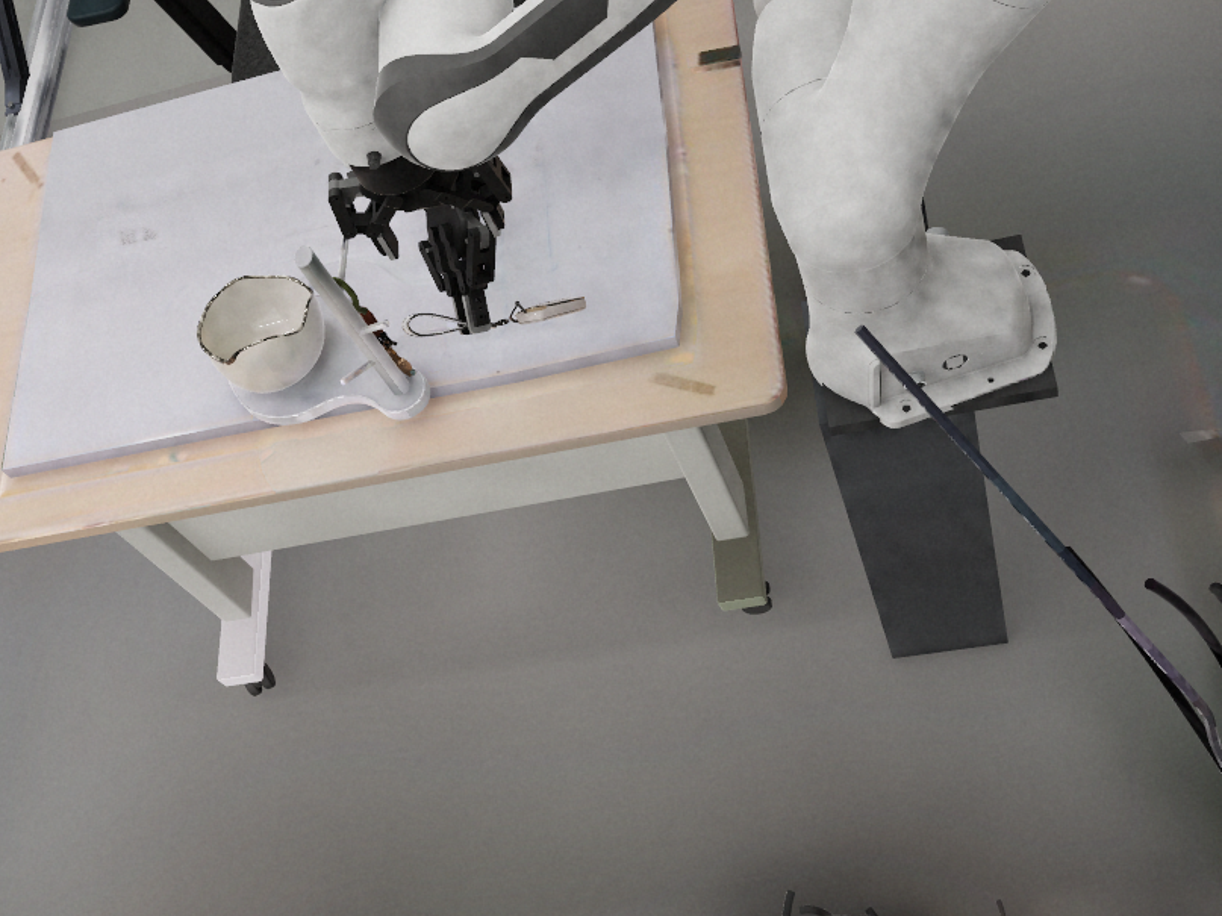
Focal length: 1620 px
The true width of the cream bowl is 0.13 m.
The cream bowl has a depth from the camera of 1.78 m.
